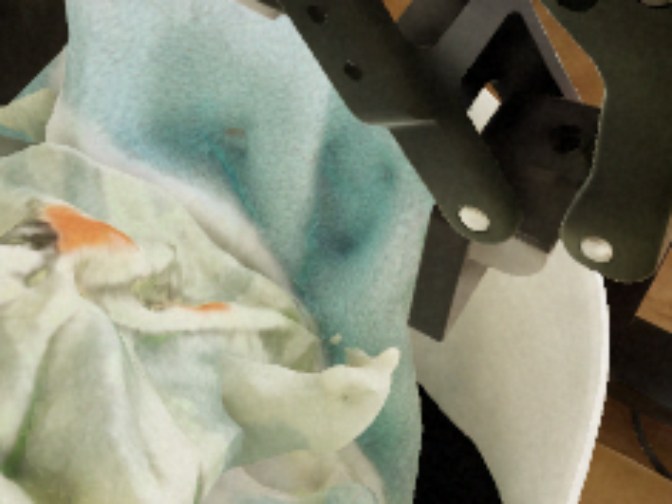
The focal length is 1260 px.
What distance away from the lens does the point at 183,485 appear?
0.359 m

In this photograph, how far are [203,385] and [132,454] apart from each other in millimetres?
62

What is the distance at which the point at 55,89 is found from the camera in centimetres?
45.7

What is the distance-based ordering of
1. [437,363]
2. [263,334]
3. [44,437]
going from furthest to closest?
[437,363], [263,334], [44,437]

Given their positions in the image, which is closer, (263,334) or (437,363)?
(263,334)

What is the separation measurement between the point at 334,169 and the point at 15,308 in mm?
154

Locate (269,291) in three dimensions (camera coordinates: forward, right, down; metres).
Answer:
(0.462, -0.024, 0.015)

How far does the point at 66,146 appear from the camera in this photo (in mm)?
436

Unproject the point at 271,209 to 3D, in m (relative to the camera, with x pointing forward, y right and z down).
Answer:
(0.470, -0.023, -0.016)

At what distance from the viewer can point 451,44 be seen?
16.7 centimetres

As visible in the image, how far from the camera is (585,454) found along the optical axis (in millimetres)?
365

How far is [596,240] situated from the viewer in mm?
167

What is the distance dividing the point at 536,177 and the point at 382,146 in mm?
284

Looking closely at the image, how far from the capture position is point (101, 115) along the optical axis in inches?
17.39

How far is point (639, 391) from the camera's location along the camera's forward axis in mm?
1181

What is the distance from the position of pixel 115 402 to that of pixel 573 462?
132 mm
